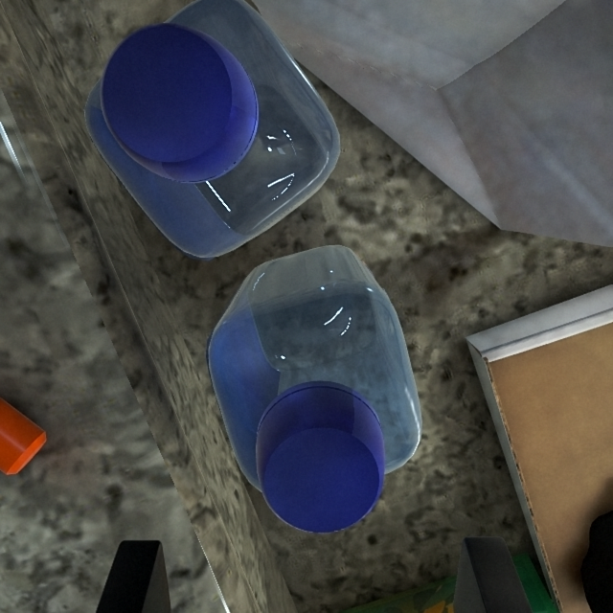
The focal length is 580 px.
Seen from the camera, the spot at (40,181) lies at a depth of 18 cm.
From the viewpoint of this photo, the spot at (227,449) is 31 cm away.
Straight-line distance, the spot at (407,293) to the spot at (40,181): 18 cm.
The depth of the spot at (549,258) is 30 cm.
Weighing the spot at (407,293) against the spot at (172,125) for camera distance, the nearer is the spot at (172,125).
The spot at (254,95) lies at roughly 13 cm from the camera.
